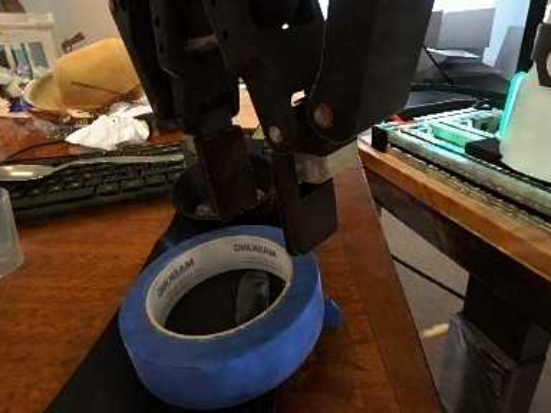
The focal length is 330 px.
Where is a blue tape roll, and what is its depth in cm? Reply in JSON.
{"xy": [191, 385], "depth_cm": 13.7}
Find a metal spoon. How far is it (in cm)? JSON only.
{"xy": [33, 171], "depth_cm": 38.1}
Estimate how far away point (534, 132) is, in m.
0.329
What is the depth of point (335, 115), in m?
0.077
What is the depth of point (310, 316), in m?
0.157
